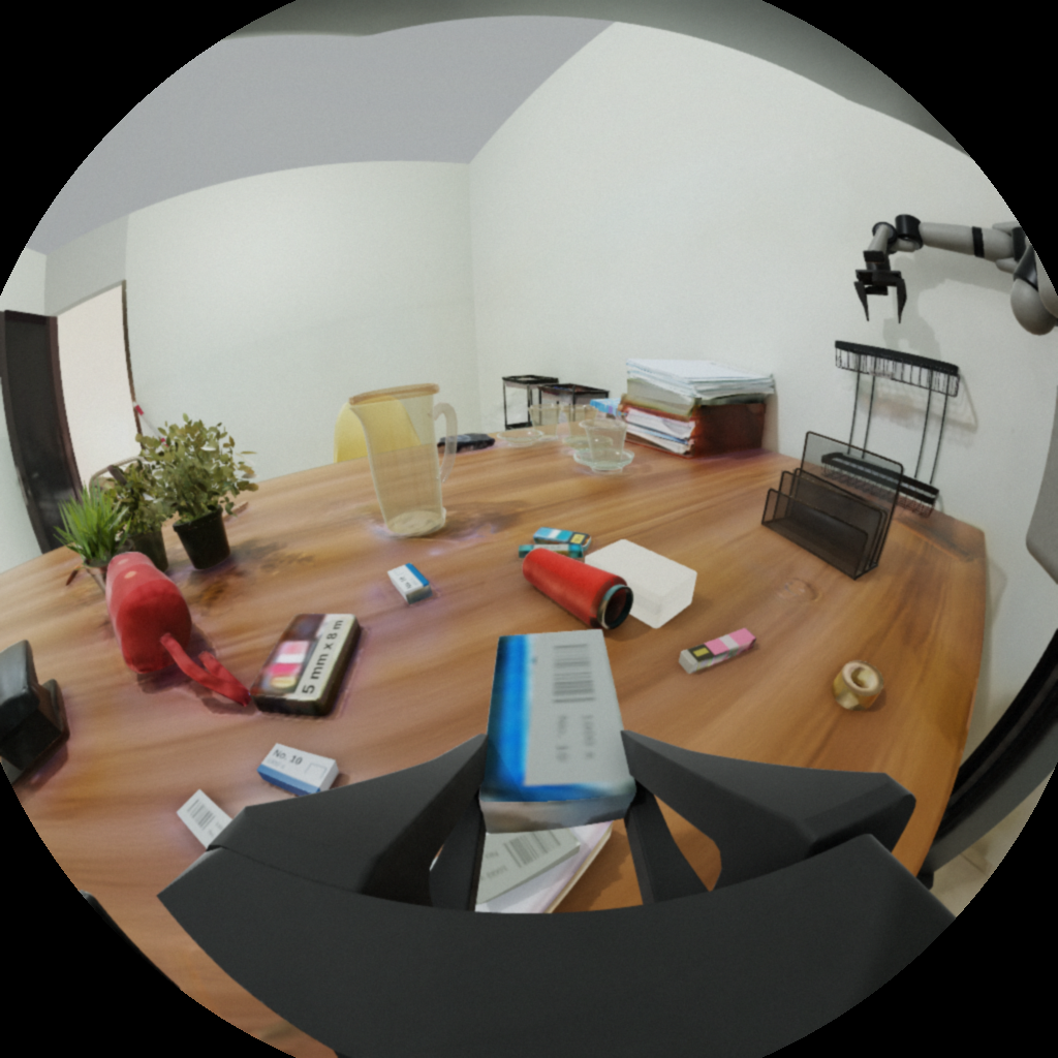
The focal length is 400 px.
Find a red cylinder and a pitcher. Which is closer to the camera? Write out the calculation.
Red cylinder: pixel (578, 595), depth ≈ 33.8 cm
Pitcher: pixel (392, 465), depth ≈ 47.9 cm
Compare the depths: 33.8 < 47.9
Closer: red cylinder
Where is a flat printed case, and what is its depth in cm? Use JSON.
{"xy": [330, 644], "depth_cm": 30.6}
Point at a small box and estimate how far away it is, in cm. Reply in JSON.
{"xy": [554, 721], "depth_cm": 10.0}
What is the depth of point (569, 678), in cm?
11.6
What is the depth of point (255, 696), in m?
0.24
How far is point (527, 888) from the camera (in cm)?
13.3
